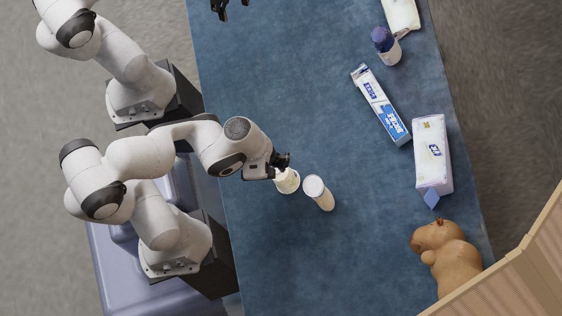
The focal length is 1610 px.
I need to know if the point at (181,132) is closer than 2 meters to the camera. no
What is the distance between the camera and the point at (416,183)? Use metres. 4.37
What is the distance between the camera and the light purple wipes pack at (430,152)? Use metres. 4.39
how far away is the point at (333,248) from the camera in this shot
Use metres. 4.49
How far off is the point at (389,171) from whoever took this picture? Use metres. 4.52
